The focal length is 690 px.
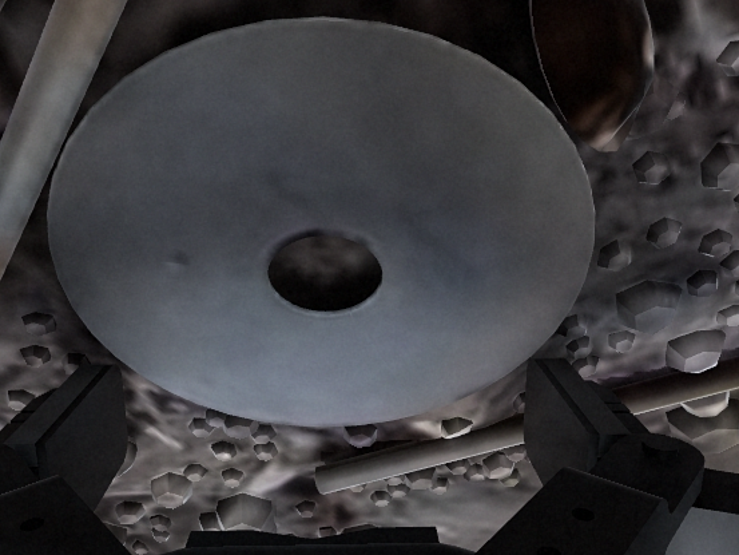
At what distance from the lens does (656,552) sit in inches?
3.27

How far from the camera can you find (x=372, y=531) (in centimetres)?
8.6

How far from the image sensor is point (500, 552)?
0.233ft

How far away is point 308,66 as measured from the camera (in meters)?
0.093

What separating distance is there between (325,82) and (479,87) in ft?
0.070

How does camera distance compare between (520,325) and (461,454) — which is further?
(461,454)

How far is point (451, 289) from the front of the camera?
0.409ft

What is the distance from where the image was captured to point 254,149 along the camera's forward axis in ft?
0.335

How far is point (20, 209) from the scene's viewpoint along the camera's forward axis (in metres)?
0.107

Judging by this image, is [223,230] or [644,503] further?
[223,230]

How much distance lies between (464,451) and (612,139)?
0.085 meters

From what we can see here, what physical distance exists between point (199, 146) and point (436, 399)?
77 millimetres

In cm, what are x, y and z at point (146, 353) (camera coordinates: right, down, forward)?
(-4.4, 1.5, 13.4)

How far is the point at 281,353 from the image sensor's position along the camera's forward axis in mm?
136

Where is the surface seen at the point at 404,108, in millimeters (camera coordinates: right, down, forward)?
(5, -24, 98)

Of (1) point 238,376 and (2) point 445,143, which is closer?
(2) point 445,143

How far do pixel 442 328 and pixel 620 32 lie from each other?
0.200 ft
